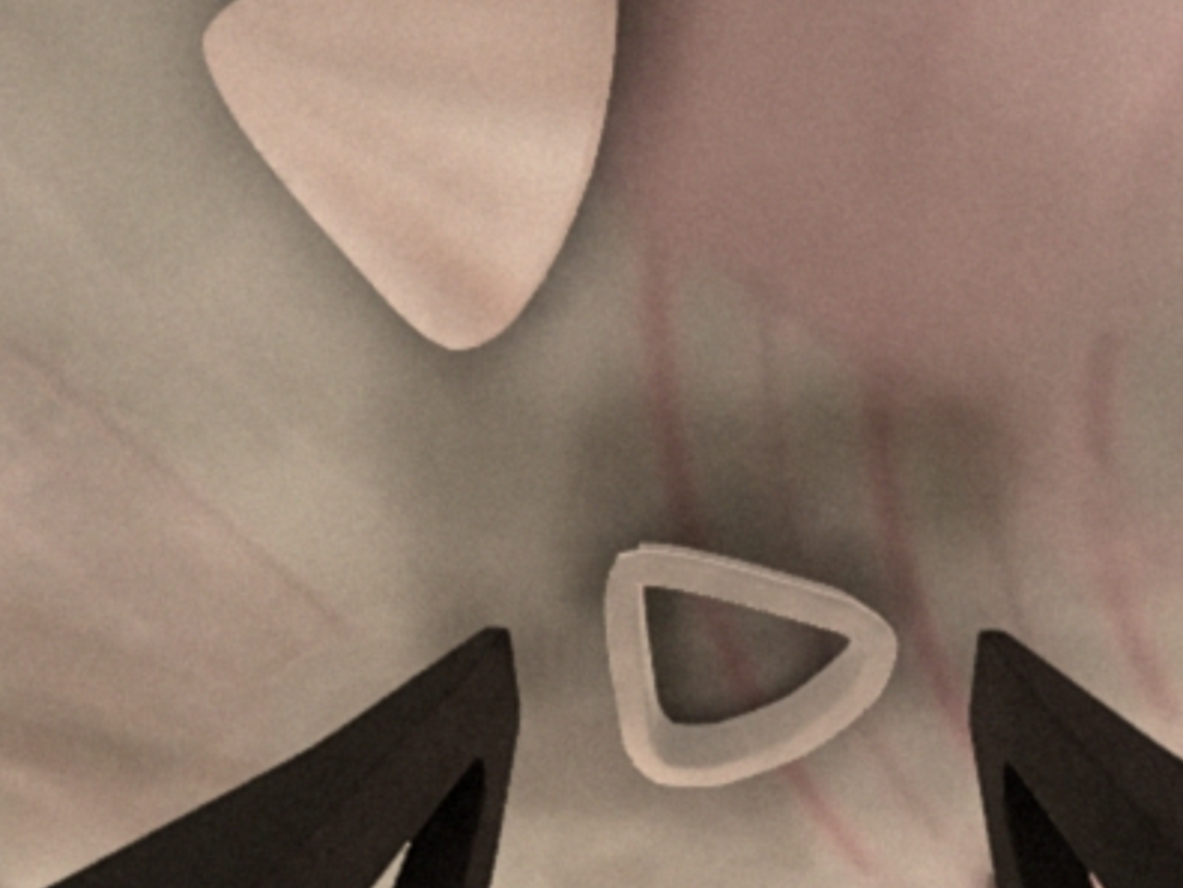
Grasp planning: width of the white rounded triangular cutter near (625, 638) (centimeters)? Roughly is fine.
Roughly 3 cm

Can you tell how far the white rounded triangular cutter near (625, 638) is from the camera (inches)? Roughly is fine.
Roughly 5 in

